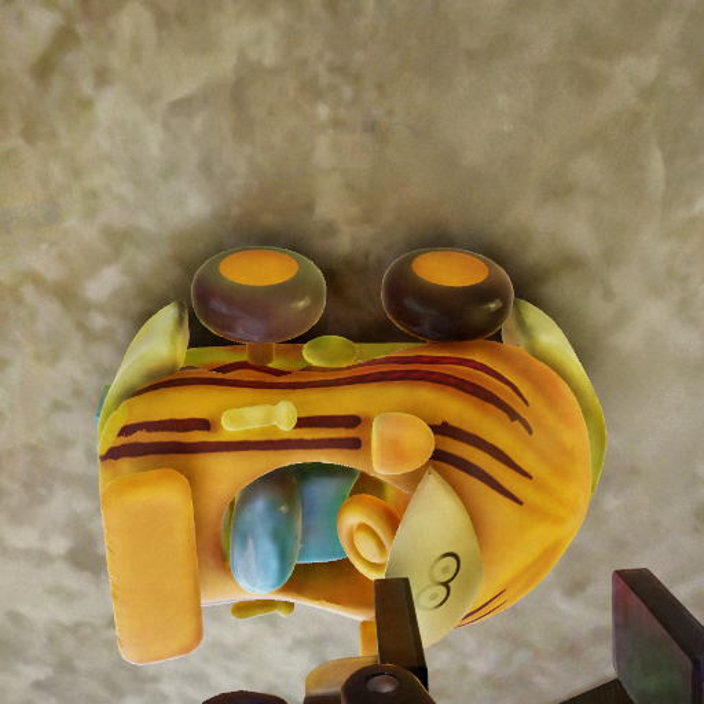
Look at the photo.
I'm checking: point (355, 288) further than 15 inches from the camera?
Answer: No
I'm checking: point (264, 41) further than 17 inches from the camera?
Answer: No
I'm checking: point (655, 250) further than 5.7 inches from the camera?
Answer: Yes
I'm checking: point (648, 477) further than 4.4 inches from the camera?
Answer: Yes
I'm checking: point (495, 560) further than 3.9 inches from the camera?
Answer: Yes
